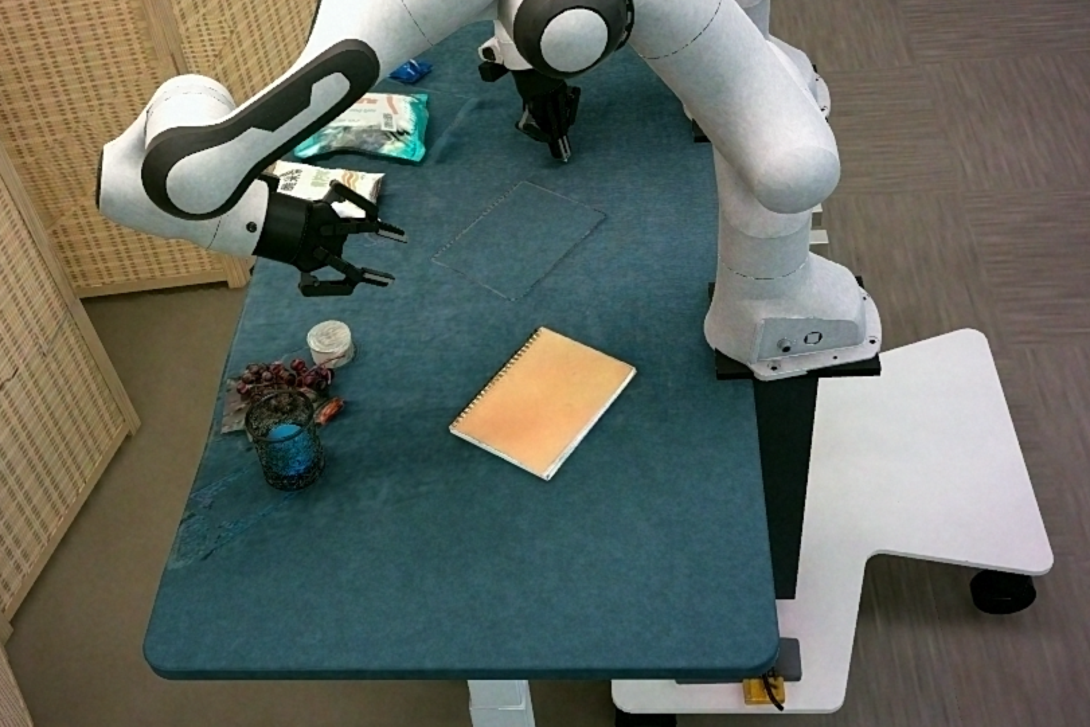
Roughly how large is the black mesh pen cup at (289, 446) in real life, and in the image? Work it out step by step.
Real size ≈ 13.0 cm
Edges: (271, 391), (303, 488)
Apparent size = √((303 - 271)² + (488 - 391)²) = 102 px
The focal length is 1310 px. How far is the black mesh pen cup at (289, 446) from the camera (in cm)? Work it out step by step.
Depth = focal length · real size / apparent size = 1310 · 13.0 / 102 = 167.0 cm
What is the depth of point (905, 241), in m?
2.88
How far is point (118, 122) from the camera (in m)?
2.76
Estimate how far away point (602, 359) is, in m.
1.73
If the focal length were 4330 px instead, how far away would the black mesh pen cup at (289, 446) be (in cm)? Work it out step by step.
Depth = focal length · real size / apparent size = 4330 · 13.0 / 102 = 551.9 cm
